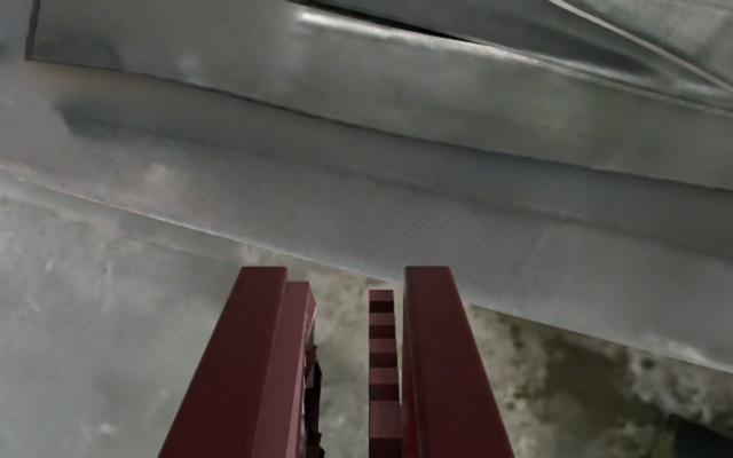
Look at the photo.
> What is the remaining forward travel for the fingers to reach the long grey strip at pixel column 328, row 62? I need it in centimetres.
34.4
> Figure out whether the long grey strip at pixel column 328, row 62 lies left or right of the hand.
left
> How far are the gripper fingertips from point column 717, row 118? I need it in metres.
0.373
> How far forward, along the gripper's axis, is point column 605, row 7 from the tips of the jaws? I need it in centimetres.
34.3
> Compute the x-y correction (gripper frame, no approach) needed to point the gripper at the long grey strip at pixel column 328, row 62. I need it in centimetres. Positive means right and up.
(-1.6, -4.6)
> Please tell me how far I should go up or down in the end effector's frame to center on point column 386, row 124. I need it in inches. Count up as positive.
-2.8
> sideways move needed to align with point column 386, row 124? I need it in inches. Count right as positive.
0.4
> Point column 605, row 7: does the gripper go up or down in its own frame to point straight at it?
down
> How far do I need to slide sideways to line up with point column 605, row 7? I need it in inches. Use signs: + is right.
4.4
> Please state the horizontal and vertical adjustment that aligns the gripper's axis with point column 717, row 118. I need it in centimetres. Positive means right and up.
(16.4, -6.9)
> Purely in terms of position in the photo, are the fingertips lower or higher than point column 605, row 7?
lower
